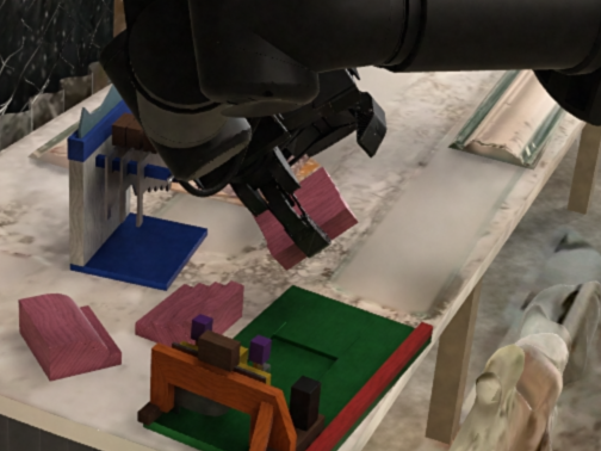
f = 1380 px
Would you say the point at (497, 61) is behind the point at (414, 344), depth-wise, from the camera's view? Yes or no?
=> no
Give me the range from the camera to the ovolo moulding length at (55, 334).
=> That's 132.4 cm.
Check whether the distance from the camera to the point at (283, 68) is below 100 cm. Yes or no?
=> yes
